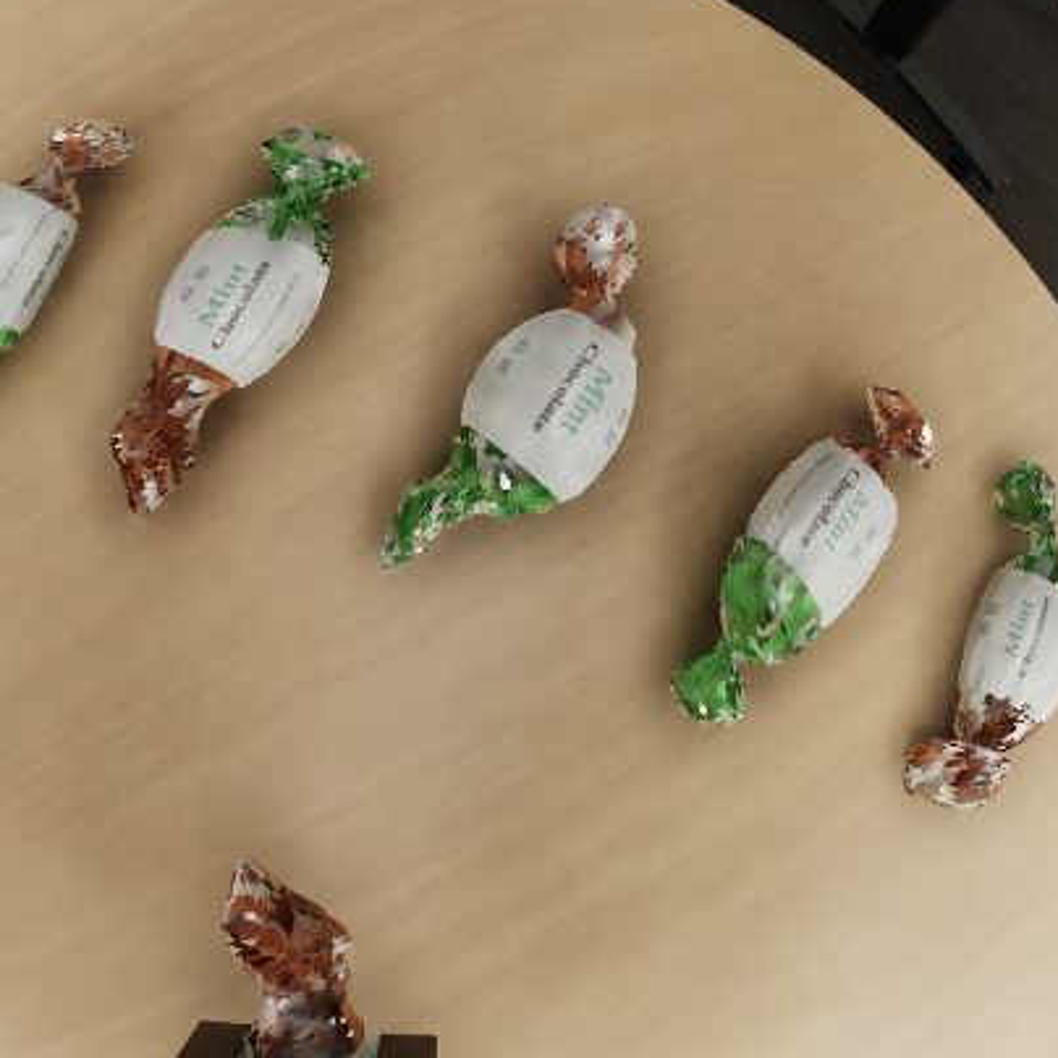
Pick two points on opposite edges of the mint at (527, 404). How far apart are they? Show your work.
Actual size ≈ 2.1 cm
Edges: (476, 374), (612, 454)
Apparent size = sqrt((612 - 476)^2 + (454 - 374)^2) = 158 px
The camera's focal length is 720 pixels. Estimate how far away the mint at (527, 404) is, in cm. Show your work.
Distance = focal length * actual size / apparent size = 720 * 2.1 / 158 = 9.6 cm
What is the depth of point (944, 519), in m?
0.100
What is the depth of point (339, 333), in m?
0.101
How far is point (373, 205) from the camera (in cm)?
10.1
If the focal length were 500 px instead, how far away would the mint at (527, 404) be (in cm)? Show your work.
Distance = focal length * actual size / apparent size = 500 * 2.1 / 158 = 6.6 cm
